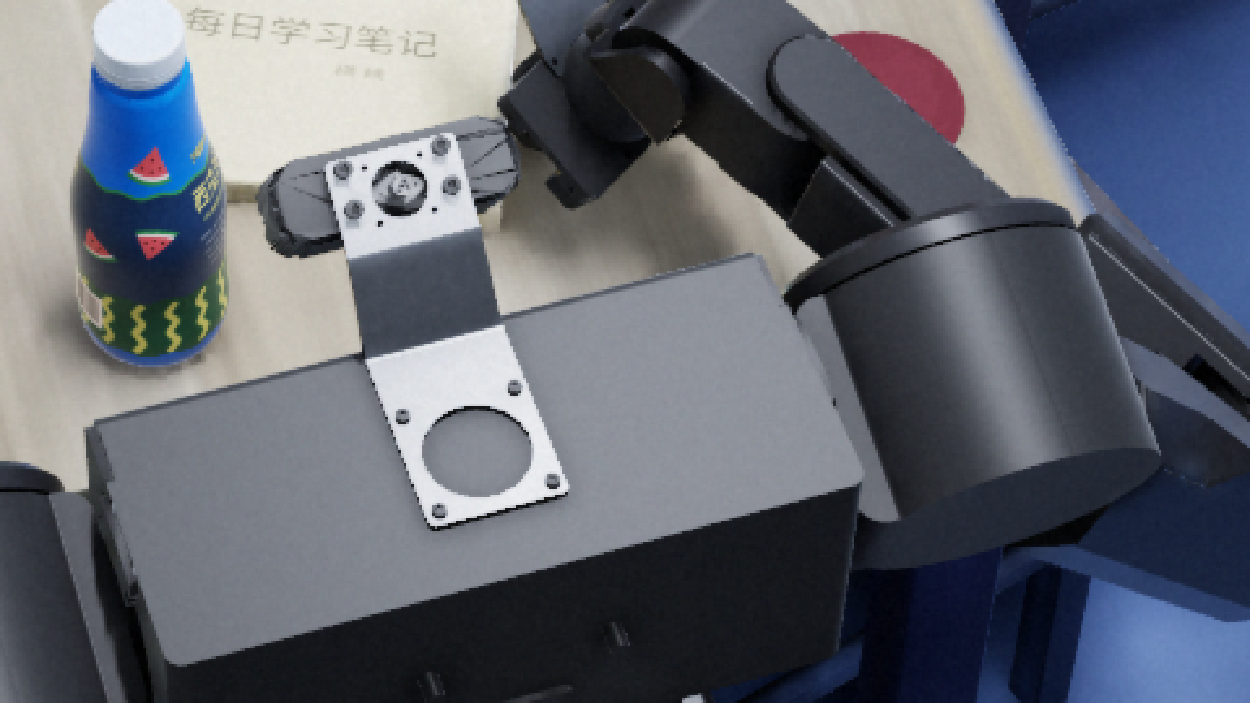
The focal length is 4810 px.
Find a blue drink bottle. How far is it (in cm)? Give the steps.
Location: (144, 220)
Endpoints: (70, 208), (226, 204)
Size in pixels = sqrt((226 - 70)**2 + (208 - 204)**2) = 156 px
Actual size ~ 7.1 cm
Depth = focal length * actual size / size in pixels = 4810 * 7.1 / 156 = 218.9 cm
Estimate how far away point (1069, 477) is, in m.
1.780
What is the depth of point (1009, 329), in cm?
176.3
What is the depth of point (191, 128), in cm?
216.9
